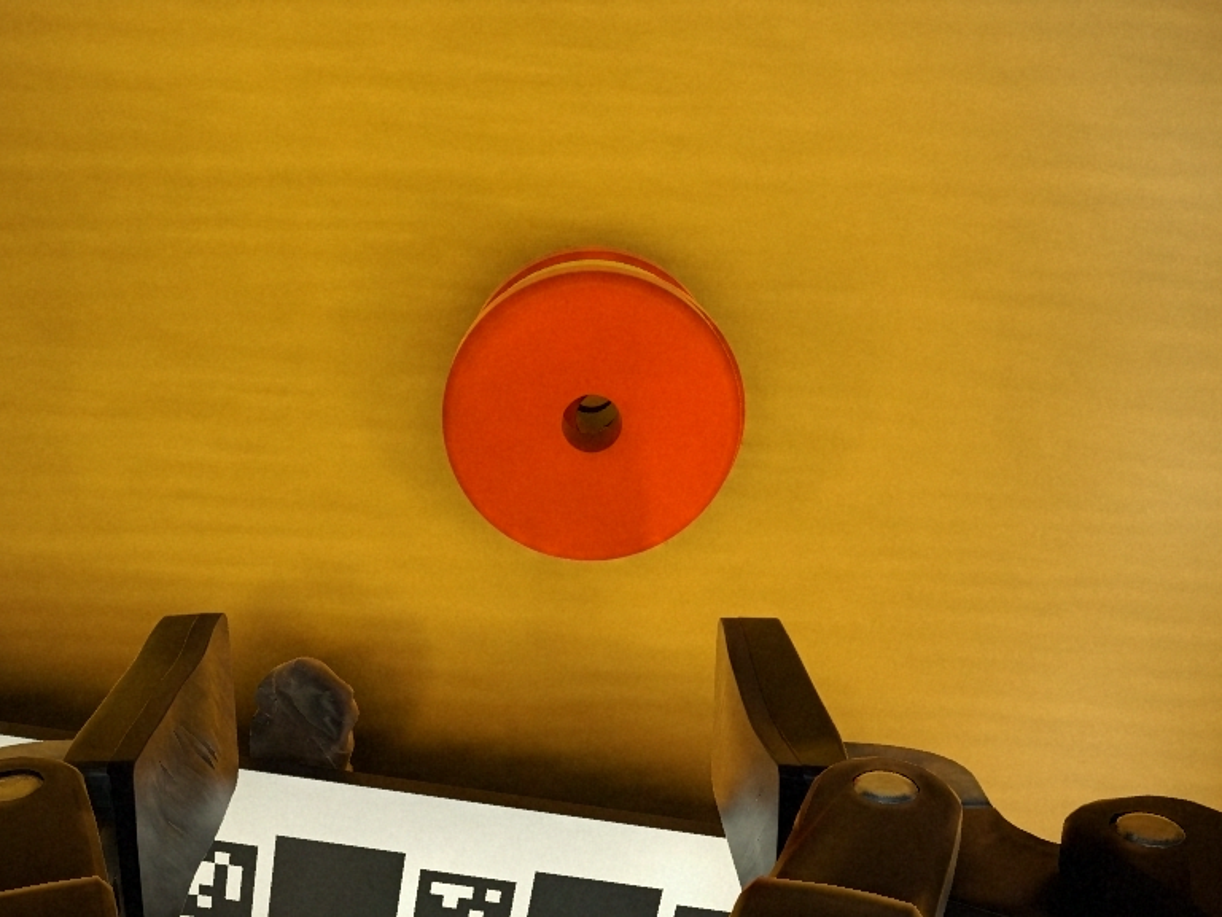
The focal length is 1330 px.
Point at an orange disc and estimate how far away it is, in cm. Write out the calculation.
Position in the image: (524, 366)
Edges: (456, 480), (723, 346)
Size in the image = √((723 - 456)² + (480 - 346)²) = 299 px
Real size ≈ 3.8 cm
Depth = focal length × real size / size in the image = 1330 × 3.8 / 299 = 16.9 cm
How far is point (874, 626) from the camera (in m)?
0.216
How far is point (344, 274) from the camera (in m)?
0.201
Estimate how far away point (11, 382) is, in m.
0.206
